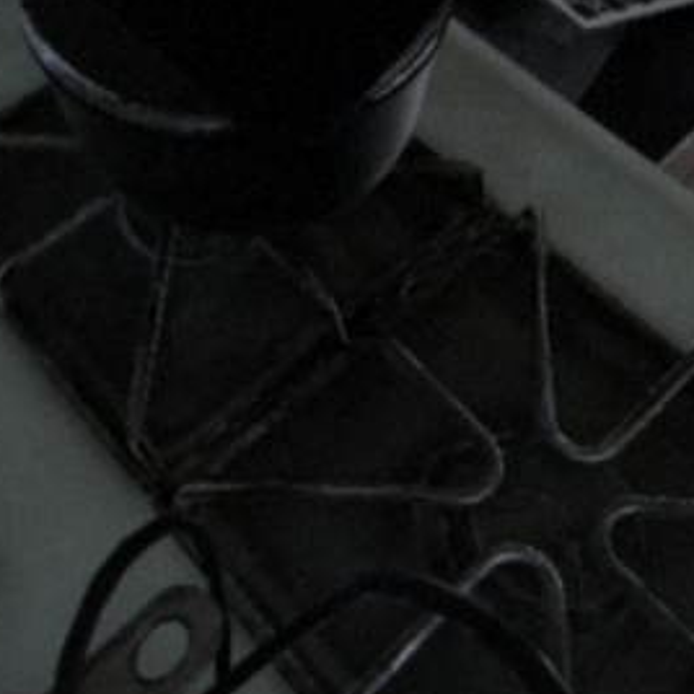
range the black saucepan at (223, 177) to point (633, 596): 21 cm
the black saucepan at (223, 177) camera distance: 28 cm
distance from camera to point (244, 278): 40 cm
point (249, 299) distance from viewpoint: 40 cm
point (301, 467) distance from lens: 36 cm
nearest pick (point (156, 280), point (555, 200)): point (156, 280)
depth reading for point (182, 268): 39 cm
